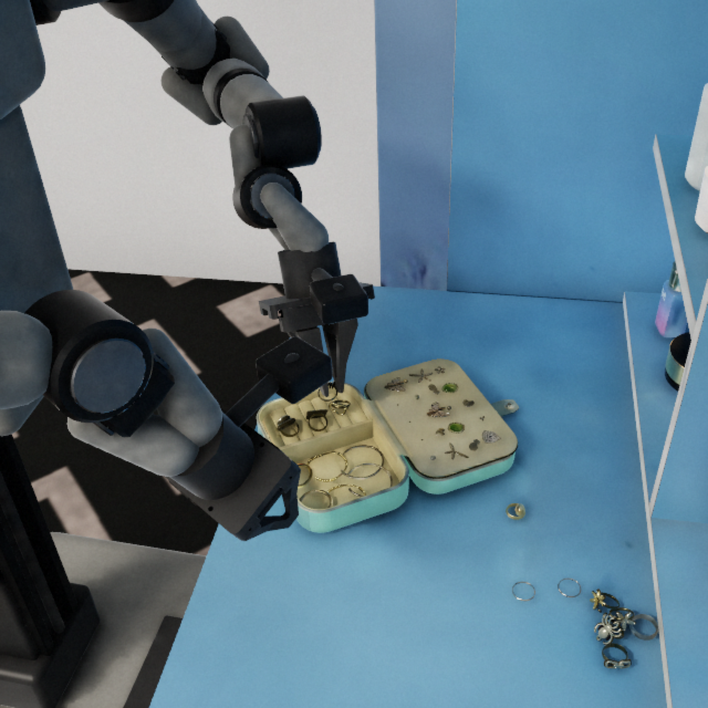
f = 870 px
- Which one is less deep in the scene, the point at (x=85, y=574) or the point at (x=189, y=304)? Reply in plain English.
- It looks like the point at (x=85, y=574) is nearer.
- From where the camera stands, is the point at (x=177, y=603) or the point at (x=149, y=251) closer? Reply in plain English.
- The nearer one is the point at (x=177, y=603).
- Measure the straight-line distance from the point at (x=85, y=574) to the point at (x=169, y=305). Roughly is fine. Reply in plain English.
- Roughly 1.0 m.
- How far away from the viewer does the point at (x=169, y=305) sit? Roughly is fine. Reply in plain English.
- Approximately 2.3 m.
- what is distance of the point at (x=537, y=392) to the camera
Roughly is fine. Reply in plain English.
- That's 0.9 m.
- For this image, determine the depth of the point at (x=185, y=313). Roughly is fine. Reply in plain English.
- I'd say 2.2 m.
